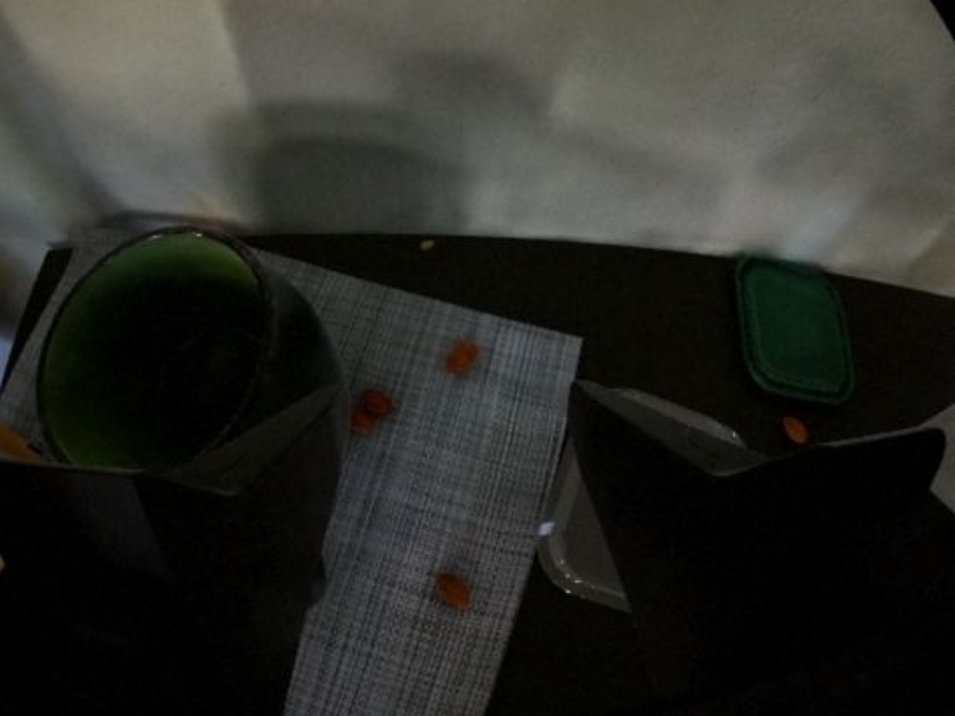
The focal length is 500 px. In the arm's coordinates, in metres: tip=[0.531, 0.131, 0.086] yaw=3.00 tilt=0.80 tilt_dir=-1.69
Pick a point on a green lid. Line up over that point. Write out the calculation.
Green lid: at (787, 361)
Going straight down, the gripper lands at: (448, 481)
Error right in the image ≈ 0.199 m
Error up in the image ≈ 0.052 m
Image right, in the arm's axes = (cos(yaw), sin(yaw)) = (cos(3.00), sin(3.00)) = (-0.990, 0.141)
Image up, in the arm's axes = (-sin(yaw), cos(yaw)) = (-0.141, -0.990)
Move = error right · image right + error up · image up = 0.199 · (-0.990, 0.141) + 0.052 · (-0.141, -0.990) = (-0.204, -0.023) m
Goal = tip + move = (0.531, 0.131) + (-0.204, -0.023) = (0.327, 0.108) m
Length of the move = √((-0.204)² + (-0.023)²) = 0.205 m
Already lined up (within 0.02 m)? 0.205 ≥ 0.02, so no
